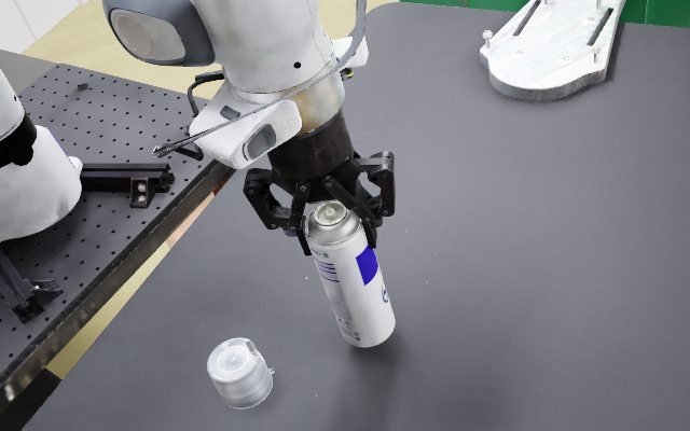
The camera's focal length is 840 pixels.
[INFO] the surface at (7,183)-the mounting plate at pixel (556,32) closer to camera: the surface at (7,183)
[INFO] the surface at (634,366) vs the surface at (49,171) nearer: the surface at (634,366)
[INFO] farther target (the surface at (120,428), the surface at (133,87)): the surface at (133,87)
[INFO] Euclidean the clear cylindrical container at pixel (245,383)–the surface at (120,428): 16 cm
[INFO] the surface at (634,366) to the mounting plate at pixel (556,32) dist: 58 cm
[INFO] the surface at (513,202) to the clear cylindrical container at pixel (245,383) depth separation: 16 cm
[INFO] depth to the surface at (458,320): 93 cm
